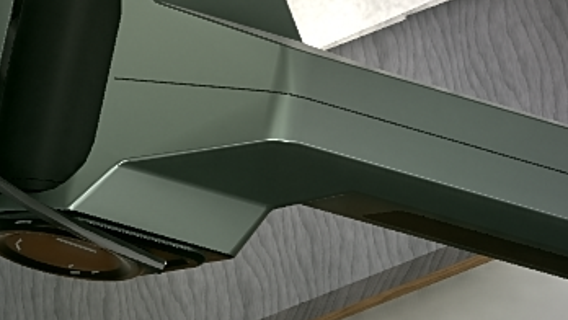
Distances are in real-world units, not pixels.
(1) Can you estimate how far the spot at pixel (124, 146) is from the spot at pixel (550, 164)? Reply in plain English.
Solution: Estimated: 0.13 m.
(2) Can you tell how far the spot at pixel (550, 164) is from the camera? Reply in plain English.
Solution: The spot at pixel (550, 164) sits about 1.06 m away.
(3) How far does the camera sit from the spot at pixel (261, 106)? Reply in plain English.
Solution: Depth: 1.04 m.
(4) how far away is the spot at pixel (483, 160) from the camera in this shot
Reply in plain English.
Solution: The camera is 1.05 m from the spot at pixel (483, 160).
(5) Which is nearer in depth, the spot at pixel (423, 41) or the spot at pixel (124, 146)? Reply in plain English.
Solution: The spot at pixel (124, 146) is closer to the camera.
